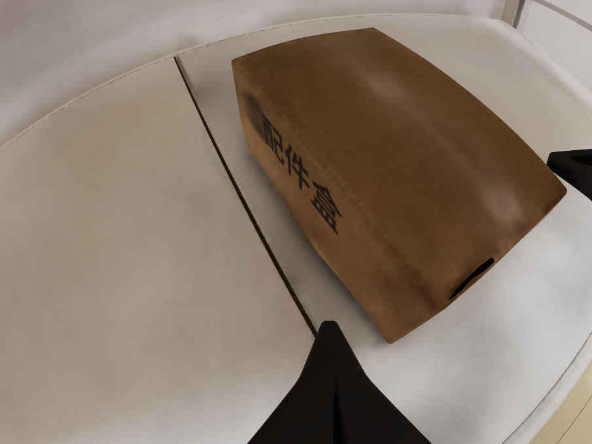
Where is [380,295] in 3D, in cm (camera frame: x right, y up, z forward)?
(3.7, -3.2, 12.6)

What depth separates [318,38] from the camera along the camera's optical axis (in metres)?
0.167

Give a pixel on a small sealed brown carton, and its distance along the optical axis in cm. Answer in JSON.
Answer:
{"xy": [376, 149], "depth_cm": 12.0}

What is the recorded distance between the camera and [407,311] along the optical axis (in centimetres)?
10.9

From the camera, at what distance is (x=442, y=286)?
0.299ft

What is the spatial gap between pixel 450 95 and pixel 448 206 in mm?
78

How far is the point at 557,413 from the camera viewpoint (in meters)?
0.673

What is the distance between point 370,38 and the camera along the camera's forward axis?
0.566 feet

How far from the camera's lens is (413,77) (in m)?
0.149

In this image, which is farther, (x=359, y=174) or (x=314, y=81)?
(x=314, y=81)

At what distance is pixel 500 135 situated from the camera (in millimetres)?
129

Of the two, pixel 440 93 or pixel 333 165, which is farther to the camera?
pixel 440 93

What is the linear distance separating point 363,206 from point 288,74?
87 millimetres

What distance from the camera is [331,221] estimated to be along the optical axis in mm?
136

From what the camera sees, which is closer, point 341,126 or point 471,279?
point 471,279

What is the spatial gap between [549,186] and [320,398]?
148 millimetres

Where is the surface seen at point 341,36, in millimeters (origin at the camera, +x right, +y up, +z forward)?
(27, 120, 170)

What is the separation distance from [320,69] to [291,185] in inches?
2.58
